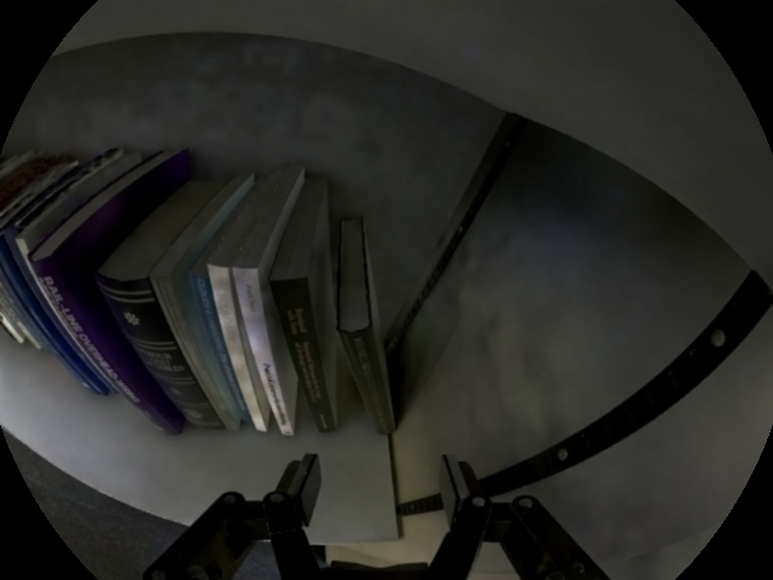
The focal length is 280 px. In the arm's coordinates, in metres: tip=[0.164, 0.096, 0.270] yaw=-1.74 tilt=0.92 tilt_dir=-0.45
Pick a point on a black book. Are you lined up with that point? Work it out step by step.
Black book: pixel (358, 295)
Where the gripper would land, going straight down: (324, 496)
Error right in the image ≈ -0.025 m (measured in the arm's xy plane; from this camera angle, the point appears right of the landing spot)
Error up in the image ≈ 0.112 m
Image right, in the arm's axes = (cos(yaw), sin(yaw)) = (cos(-1.74), sin(-1.74)) = (-0.168, -0.986)
Image up, in the arm's axes = (-sin(yaw), cos(yaw)) = (0.986, -0.168)
Move = error right · image right + error up · image up = -0.025 · (-0.168, -0.986) + 0.112 · (0.986, -0.168) = (0.115, 0.006) m
Target = tip + move = (0.164, 0.096) + (0.115, 0.006) = (0.279, 0.102) m
Length of the move = √(0.115² + 0.006²) = 0.115 m
Lined up (within 0.02 m)? 0.115 ≥ 0.02, so no
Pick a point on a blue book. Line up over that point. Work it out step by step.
Blue book: pixel (92, 388)
Where the gripper would land, going straight down: (324, 496)
Error right in the image ≈ -0.309 m
Error up in the image ≈ 0.024 m
Image right, in the arm's axes = (cos(yaw), sin(yaw)) = (cos(-1.74), sin(-1.74)) = (-0.168, -0.986)
Image up, in the arm's axes = (-sin(yaw), cos(yaw)) = (0.986, -0.168)
Move = error right · image right + error up · image up = -0.309 · (-0.168, -0.986) + 0.024 · (0.986, -0.168) = (0.076, 0.301) m
Target = tip + move = (0.164, 0.096) + (0.076, 0.301) = (0.240, 0.397) m
Length of the move = √(0.076² + 0.301²) = 0.310 m
Lined up to begin with (within 0.02 m)? 0.310 ≥ 0.02, so no
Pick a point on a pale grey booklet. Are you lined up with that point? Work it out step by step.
Pale grey booklet: pixel (197, 346)
Where the gripper would land, going straight down: (324, 496)
Error right in the image ≈ -0.130 m
Error up in the image ≈ 0.058 m
Image right, in the arm's axes = (cos(yaw), sin(yaw)) = (cos(-1.74), sin(-1.74)) = (-0.168, -0.986)
Image up, in the arm's axes = (-sin(yaw), cos(yaw)) = (0.986, -0.168)
Move = error right · image right + error up · image up = -0.130 · (-0.168, -0.986) + 0.058 · (0.986, -0.168) = (0.079, 0.118) m
Target = tip + move = (0.164, 0.096) + (0.079, 0.118) = (0.243, 0.214) m
Length of the move = √(0.079² + 0.118²) = 0.142 m
Lined up (within 0.02 m)? 0.142 ≥ 0.02, so no
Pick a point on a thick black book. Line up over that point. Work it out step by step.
Thick black book: pixel (189, 197)
Where the gripper would land, going straight down: (324, 496)
Error right in the image ≈ -0.190 m
Error up in the image ≈ 0.157 m
Image right, in the arm's axes = (cos(yaw), sin(yaw)) = (cos(-1.74), sin(-1.74)) = (-0.168, -0.986)
Image up, in the arm's axes = (-sin(yaw), cos(yaw)) = (0.986, -0.168)
Move = error right · image right + error up · image up = -0.190 · (-0.168, -0.986) + 0.157 · (0.986, -0.168) = (0.187, 0.161) m
Target = tip + move = (0.164, 0.096) + (0.187, 0.161) = (0.351, 0.257) m
Length of the move = √(0.187² + 0.161²) = 0.247 m
Lined up to begin with (within 0.02 m)? 0.247 ≥ 0.02, so no
